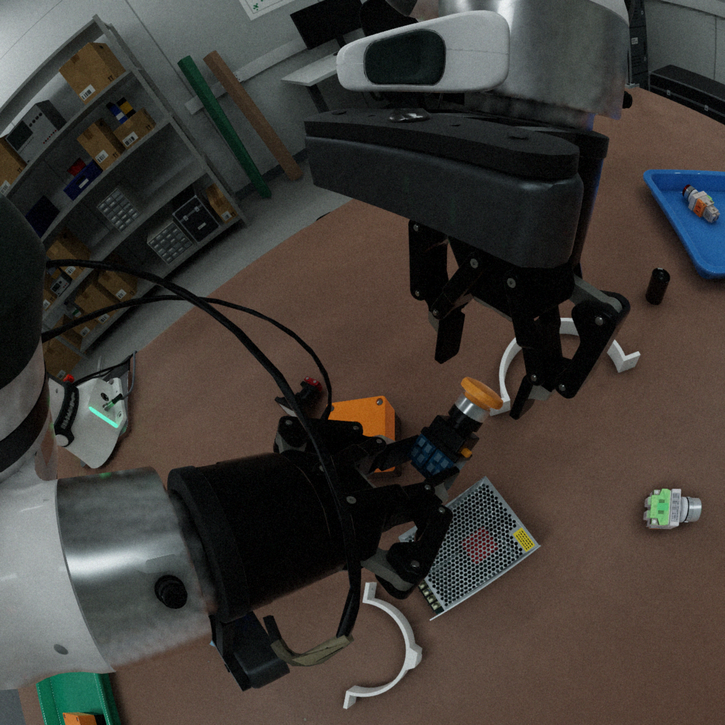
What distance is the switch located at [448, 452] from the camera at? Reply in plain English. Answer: 25.0 centimetres.
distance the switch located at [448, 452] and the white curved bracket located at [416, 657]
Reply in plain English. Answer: Just about 23.1 centimetres.
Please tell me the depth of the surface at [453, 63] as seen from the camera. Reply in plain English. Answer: Approximately 10.4 centimetres.
